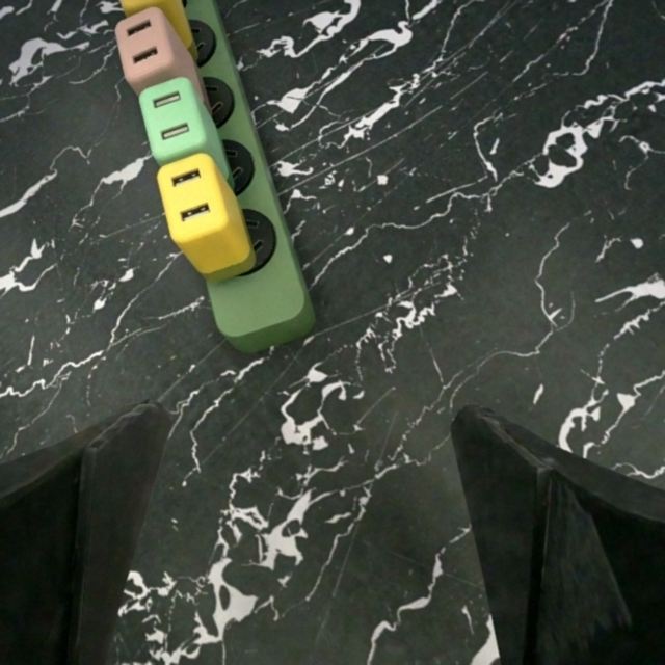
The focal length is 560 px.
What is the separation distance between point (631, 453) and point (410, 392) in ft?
0.339

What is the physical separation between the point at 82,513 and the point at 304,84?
302mm

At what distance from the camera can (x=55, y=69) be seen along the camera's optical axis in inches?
14.49

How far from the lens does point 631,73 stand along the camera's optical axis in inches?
12.33

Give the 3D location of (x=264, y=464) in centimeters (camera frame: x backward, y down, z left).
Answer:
(-27.4, 6.5, 3.4)

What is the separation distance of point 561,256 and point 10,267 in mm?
310

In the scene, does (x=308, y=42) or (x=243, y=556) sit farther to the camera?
(x=308, y=42)

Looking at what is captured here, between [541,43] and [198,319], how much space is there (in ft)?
0.840

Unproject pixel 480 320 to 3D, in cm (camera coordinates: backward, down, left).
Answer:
(-28.2, -0.6, -7.5)

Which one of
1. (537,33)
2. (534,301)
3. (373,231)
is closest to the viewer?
(534,301)

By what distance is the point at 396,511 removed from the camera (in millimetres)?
259

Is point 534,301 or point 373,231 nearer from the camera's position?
point 534,301

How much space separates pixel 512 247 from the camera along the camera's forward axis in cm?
29.1

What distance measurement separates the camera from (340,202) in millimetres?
312

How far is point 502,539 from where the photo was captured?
0.112m

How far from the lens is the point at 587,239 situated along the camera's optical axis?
287 millimetres

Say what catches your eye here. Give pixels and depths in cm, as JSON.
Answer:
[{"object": "yellow block", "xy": [209, 248], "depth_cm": 23.9}]

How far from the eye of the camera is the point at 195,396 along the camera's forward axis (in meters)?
0.288
